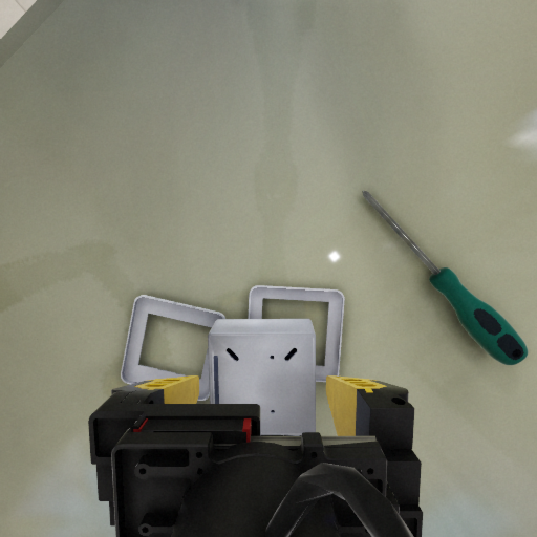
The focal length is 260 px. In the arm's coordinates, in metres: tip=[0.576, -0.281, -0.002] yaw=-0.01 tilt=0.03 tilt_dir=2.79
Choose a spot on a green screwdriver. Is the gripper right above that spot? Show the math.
Green screwdriver: pixel (475, 325)
Going straight down, the gripper lands at: (263, 377)
Gap right in the picture ≈ 0.181 m
Gap up in the picture ≈ 0.035 m
Picture right, in the arm's axes = (cos(yaw), sin(yaw)) = (cos(-0.01), sin(-0.01)) = (1.000, -0.010)
Picture up, in the arm's axes = (-sin(yaw), cos(yaw)) = (0.010, 1.000)
Move = gap right × picture right + gap up × picture up = 0.181 × (1.000, -0.010) + 0.035 × (0.010, 1.000) = (0.181, 0.033) m
Target = tip + move = (0.576, -0.281) + (0.181, 0.033) = (0.757, -0.248) m
Length of the move = √(0.181² + 0.033²) = 0.184 m
Lined up (within 0.02 m)? 0.184 ≥ 0.02, so no
